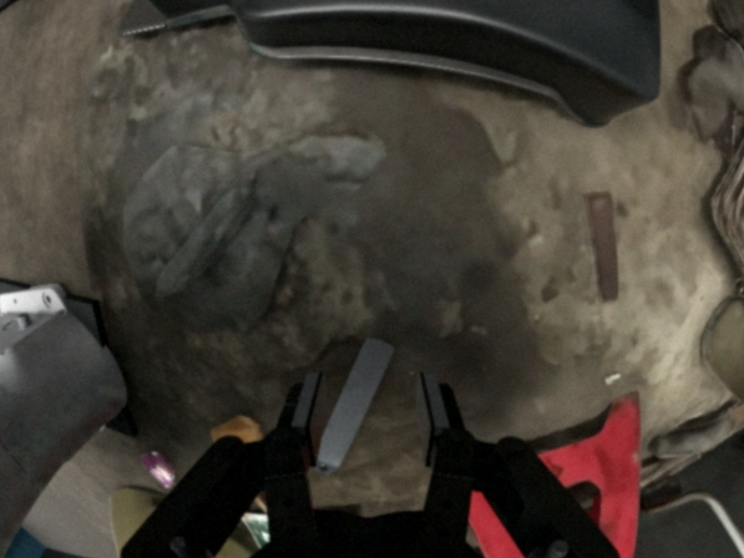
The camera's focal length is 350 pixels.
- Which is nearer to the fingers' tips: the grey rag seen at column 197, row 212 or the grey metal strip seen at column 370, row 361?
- the grey metal strip
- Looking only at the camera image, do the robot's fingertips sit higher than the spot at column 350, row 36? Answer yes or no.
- no
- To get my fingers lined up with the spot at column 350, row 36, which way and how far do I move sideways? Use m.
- left: 0.010 meters
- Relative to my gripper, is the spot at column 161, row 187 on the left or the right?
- left
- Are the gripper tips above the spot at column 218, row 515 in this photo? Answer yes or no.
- yes
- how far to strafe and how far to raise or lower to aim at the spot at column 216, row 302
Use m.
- left: 0.111 meters / up: 0.006 meters
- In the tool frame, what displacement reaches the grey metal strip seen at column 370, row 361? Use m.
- left: 0.002 meters / down: 0.042 meters / forward: 0.092 meters
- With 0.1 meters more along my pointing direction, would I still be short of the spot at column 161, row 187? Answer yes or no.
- no
